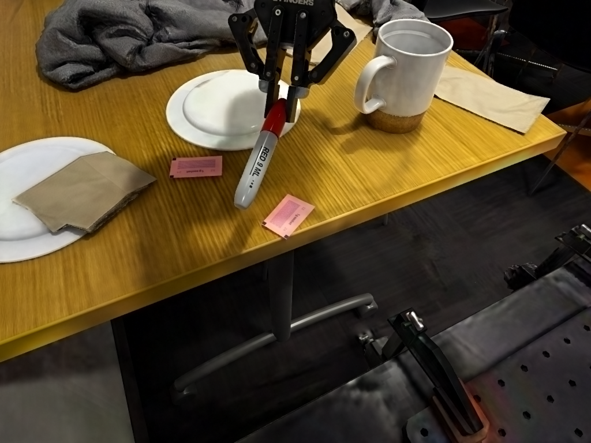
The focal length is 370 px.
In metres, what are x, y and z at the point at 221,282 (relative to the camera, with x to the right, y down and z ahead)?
(-0.248, 0.206, 1.248)

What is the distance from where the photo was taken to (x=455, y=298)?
4.029ft

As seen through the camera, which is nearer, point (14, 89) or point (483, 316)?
point (483, 316)

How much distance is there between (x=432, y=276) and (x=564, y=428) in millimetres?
1040

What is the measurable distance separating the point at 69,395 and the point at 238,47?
2.025ft

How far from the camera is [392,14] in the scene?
654 millimetres

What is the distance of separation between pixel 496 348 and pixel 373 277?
956 millimetres

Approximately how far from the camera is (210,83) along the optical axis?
0.549 metres

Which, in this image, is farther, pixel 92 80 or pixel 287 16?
pixel 92 80

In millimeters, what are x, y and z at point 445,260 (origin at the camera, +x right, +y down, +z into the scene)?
(531, 138, 1318)

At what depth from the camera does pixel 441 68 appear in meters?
0.439

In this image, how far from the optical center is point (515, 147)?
0.497 meters

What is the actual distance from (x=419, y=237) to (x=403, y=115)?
97.3 cm

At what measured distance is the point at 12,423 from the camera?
1.475 feet

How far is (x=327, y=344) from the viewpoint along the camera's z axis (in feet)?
3.701

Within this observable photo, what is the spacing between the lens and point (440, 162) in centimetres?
47.5

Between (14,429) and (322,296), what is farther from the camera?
(322,296)
